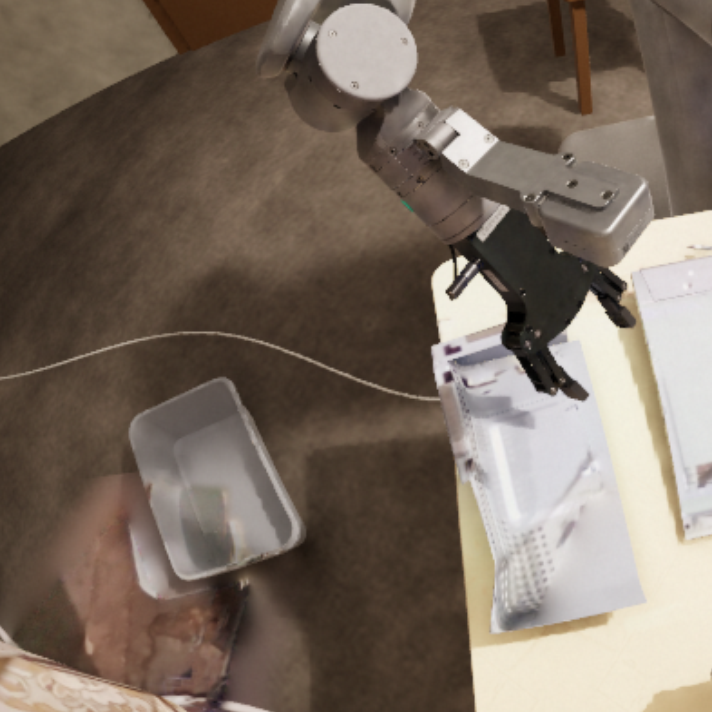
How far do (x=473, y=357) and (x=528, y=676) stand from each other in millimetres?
316

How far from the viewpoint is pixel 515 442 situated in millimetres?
549

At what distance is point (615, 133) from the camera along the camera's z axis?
1054 mm

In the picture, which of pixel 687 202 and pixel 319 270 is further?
pixel 319 270

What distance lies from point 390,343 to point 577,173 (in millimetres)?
1106

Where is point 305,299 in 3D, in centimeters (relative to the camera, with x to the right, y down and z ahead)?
(-12.8, -14.0, 149.8)

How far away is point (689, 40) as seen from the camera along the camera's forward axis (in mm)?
688

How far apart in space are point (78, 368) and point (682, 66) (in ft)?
5.676

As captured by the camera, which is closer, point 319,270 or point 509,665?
point 509,665

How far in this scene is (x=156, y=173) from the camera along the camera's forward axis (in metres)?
1.958

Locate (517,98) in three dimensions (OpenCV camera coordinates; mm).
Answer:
(443, -726, 1527)

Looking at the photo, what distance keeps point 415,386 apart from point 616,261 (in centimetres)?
105.4

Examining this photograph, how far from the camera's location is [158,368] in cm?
158.7

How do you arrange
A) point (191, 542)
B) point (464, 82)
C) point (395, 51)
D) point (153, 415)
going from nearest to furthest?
point (395, 51) < point (191, 542) < point (153, 415) < point (464, 82)

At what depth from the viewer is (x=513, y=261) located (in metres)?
0.368

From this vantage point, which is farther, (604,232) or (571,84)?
(571,84)

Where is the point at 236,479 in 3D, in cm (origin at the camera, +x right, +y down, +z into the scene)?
(-28.1, 28.6, 135.7)

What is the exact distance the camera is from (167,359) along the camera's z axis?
1.588m

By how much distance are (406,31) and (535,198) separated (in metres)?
0.124

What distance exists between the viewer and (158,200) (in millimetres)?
1888

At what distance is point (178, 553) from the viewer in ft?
3.964

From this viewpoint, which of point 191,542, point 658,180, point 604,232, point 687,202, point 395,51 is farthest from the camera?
point 191,542

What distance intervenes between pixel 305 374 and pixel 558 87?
41.49 inches
